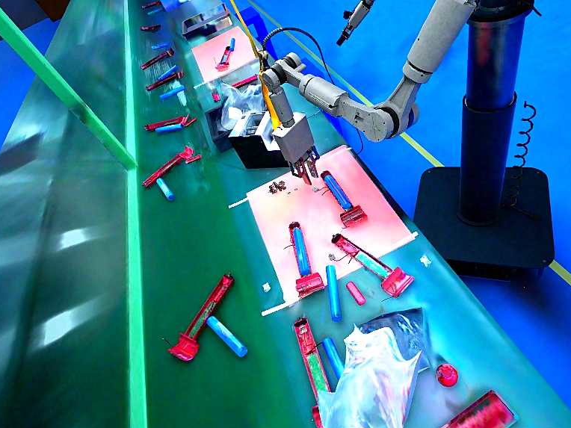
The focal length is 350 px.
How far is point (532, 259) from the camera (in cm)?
132.2
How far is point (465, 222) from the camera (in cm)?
149.4
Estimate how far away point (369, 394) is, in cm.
59.5
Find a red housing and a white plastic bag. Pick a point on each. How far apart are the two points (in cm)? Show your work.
Red housing: at (157, 175), depth ≈ 143.2 cm
White plastic bag: at (366, 398), depth ≈ 59.1 cm
Gap in the image plane ≈ 85.3 cm
Depth gap = 143.2 − 59.1 = 84.1 cm
Straight-line distance = √(gap in the image plane² + depth gap²) = √(85.3² + 84.1²) = 119.8 cm
